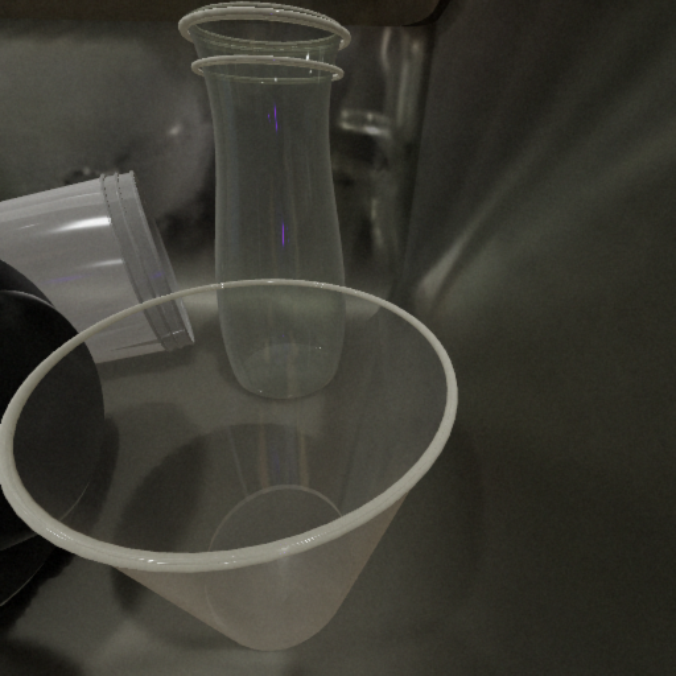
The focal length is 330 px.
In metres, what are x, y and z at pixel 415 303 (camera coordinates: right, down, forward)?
(0.043, -0.019, 0.183)

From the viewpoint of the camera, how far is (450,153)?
0.13 meters

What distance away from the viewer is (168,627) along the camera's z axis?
3.65 inches

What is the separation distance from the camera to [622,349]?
0.141 ft

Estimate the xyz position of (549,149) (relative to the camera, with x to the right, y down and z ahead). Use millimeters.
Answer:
(40, -35, 62)

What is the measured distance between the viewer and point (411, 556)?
101 millimetres

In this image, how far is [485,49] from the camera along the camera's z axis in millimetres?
97

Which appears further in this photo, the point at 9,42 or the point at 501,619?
the point at 9,42

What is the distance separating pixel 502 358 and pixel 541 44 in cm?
6.5

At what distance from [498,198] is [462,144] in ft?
0.15

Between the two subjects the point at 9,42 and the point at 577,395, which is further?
the point at 9,42

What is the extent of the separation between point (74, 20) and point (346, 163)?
166 mm

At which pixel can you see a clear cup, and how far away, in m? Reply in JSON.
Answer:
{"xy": [210, 457], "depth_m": 0.108}

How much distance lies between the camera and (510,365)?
7.2 centimetres

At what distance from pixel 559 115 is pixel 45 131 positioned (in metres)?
0.29

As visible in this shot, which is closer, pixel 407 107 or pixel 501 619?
pixel 501 619

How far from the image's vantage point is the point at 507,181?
0.257 feet

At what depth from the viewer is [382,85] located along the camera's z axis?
0.619 ft

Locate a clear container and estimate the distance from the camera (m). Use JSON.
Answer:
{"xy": [242, 67], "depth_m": 0.106}
